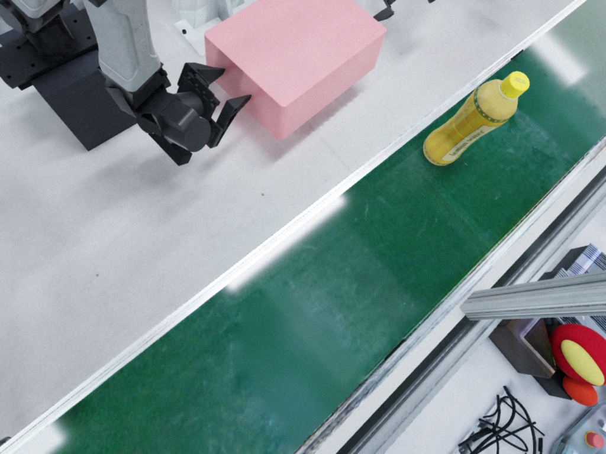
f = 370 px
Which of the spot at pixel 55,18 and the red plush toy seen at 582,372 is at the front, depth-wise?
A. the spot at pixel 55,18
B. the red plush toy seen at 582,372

A

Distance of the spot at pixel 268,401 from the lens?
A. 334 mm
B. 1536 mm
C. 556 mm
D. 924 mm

C

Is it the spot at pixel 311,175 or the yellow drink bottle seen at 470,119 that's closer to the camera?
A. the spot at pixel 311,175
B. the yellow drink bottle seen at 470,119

B

